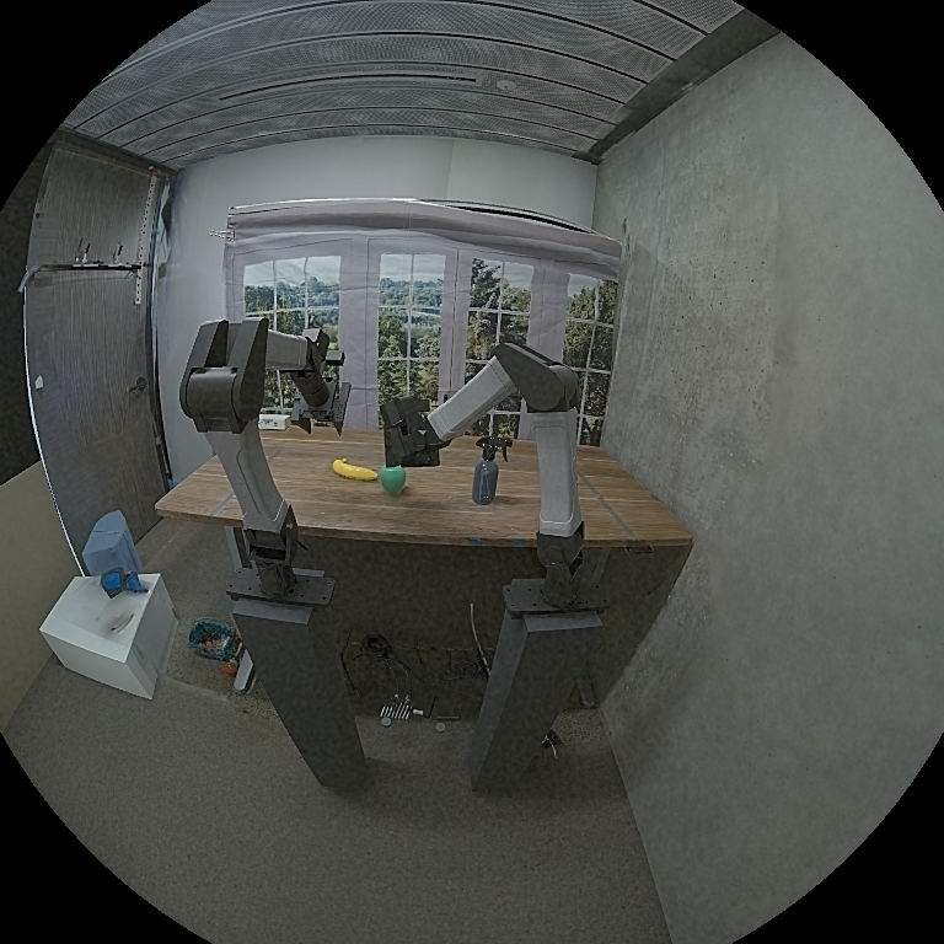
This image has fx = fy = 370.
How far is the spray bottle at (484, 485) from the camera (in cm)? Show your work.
True span ~ 11.8 cm
Opposite edges: (483, 505), (487, 459)
Span in pixels = sqrt((487 - 483)**2 + (505 - 459)**2) = 46 px
Distance = focal length * true span / span in pixels = 370 * 11.8 / 46 = 94.9 cm
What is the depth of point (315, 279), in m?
1.164
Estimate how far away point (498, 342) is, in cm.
137.1
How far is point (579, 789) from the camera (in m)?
0.915
